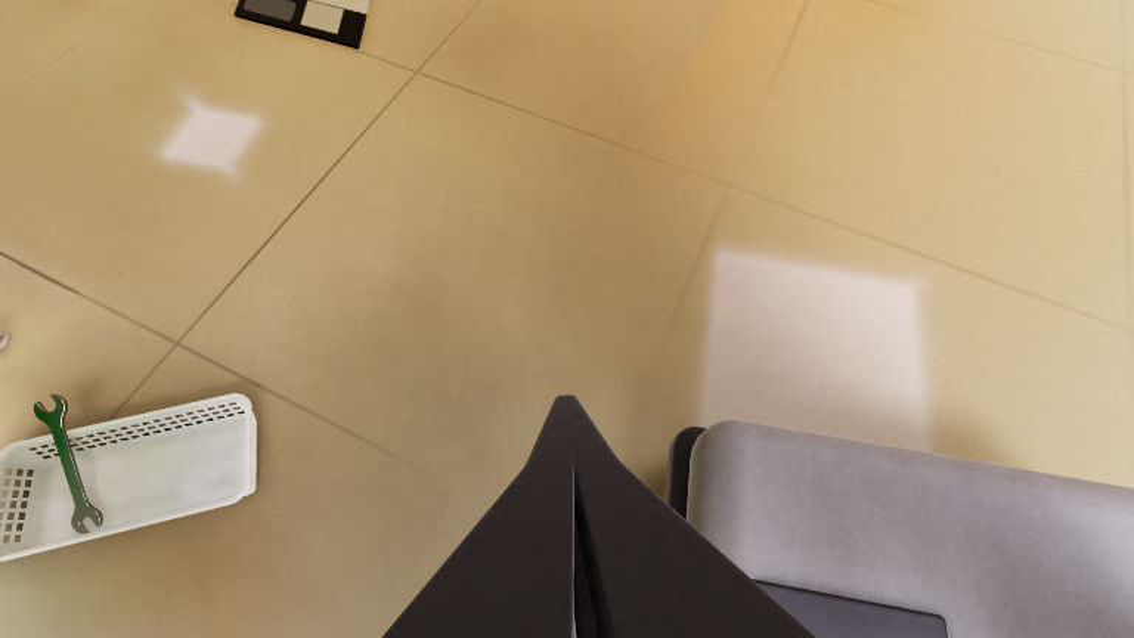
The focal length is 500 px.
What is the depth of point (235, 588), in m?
0.561
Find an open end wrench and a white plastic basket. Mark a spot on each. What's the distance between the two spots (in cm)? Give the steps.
Open end wrench: at (74, 477), depth ≈ 57.5 cm
White plastic basket: at (205, 460), depth ≈ 61.8 cm
Offset in the image plane ≈ 11.9 cm
Depth offset = 61.8 - 57.5 = 4.3 cm
Distance = √(offset in the image plane² + depth offset²) = √(11.9² + 4.3²) = 12.7 cm
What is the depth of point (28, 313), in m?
0.700
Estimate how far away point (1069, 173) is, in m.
0.849
